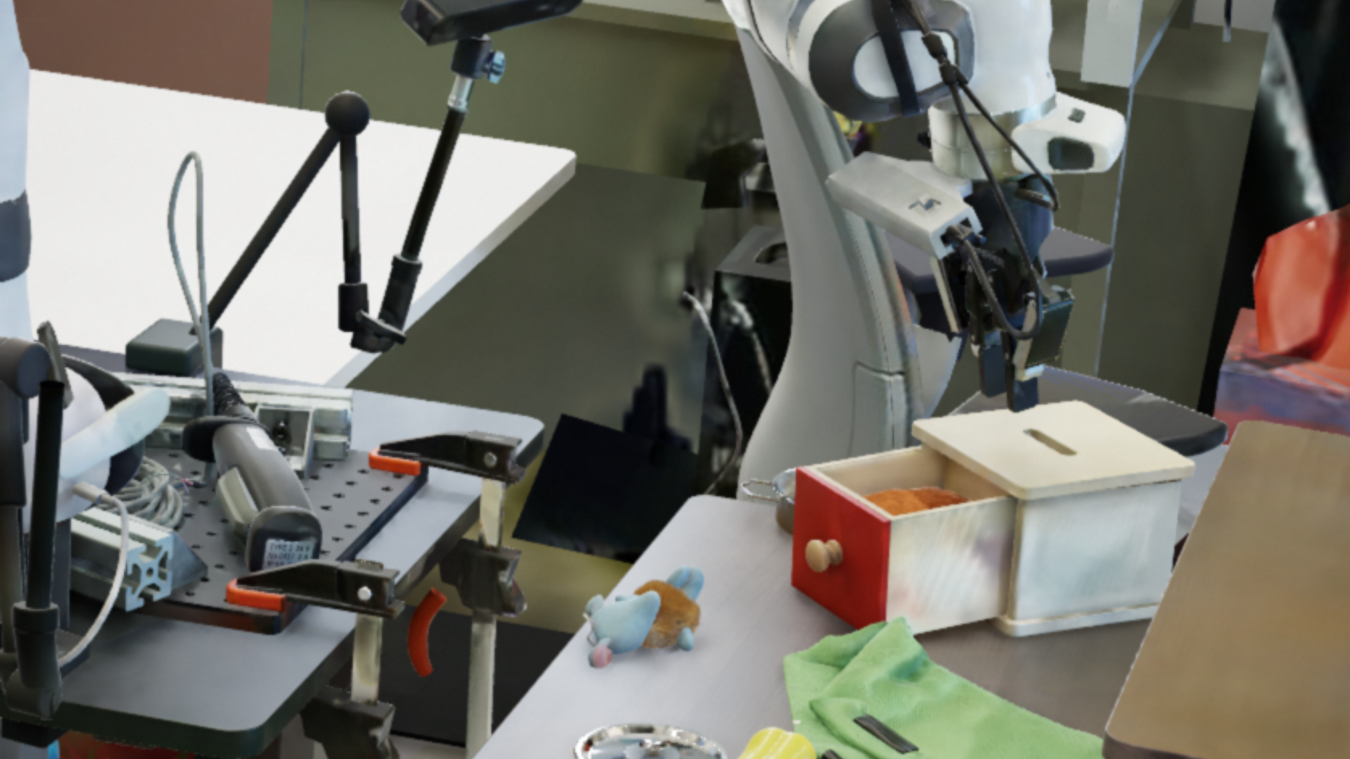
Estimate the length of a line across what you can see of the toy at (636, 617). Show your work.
True size ≈ 7.8 cm
Edge pixels: (591, 627), (700, 605)
Size in the image = √((700 − 591)² + (627 − 605)²) = 111 px
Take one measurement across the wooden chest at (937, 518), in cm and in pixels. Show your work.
True size ≈ 27.2 cm
Edge pixels: (794, 518), (1177, 518)
Size in the image = 1177 − 794 = 383 px
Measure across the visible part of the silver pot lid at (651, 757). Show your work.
True size ≈ 9.8 cm
Edge pixels: (575, 757), (729, 757)
Size in the image = 729 − 575 = 154 px
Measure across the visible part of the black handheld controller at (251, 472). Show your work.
True size ≈ 5.1 cm
Edge pixels: (215, 493), (283, 456)
Size in the image = √((283 − 215)² + (493 − 456)²) = 77 px
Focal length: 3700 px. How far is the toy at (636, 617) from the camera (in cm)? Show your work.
Distance = focal length × true size ÷ size in the image = 3700 × 7.8 ÷ 111 = 260.0 cm
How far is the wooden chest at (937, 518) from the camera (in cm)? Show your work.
Distance = focal length × true size ÷ size in the image = 3700 × 27.2 ÷ 383 = 262.8 cm
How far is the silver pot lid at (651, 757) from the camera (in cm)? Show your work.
Distance = focal length × true size ÷ size in the image = 3700 × 9.8 ÷ 154 = 235.5 cm
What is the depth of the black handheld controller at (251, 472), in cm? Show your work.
Distance = focal length × true size ÷ size in the image = 3700 × 5.1 ÷ 77 = 245.1 cm
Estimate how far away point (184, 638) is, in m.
2.24
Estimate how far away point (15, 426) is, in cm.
202.6
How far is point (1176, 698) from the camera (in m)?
2.16
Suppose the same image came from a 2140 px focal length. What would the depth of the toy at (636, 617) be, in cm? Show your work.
Distance = focal length × true size ÷ size in the image = 2140 × 7.8 ÷ 111 = 150.4 cm
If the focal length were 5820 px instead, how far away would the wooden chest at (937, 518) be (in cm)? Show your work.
Distance = focal length × true size ÷ size in the image = 5820 × 27.2 ÷ 383 = 413.3 cm
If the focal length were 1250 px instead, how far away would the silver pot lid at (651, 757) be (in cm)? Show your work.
Distance = focal length × true size ÷ size in the image = 1250 × 9.8 ÷ 154 = 79.5 cm
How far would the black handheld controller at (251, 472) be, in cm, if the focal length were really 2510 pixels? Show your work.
Distance = focal length × true size ÷ size in the image = 2510 × 5.1 ÷ 77 = 166.2 cm
